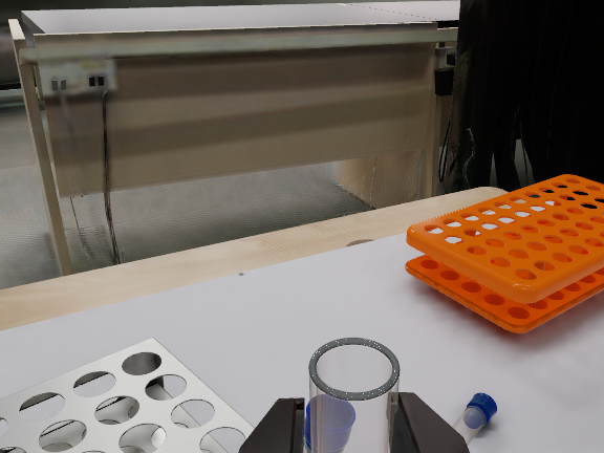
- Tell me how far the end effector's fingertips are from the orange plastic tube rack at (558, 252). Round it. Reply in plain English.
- approx 16 in
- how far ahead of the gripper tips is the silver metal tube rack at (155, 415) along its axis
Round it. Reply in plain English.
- 4 in in the pointing direction.
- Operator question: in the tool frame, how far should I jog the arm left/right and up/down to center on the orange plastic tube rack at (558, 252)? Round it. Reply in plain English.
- Move the gripper 7 in right and 6 in down.
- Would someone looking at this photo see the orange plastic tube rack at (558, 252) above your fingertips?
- Yes.
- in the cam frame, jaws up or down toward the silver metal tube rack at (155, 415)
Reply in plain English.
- Go down.
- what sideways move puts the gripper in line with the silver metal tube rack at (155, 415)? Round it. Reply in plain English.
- Should be 3 in left.
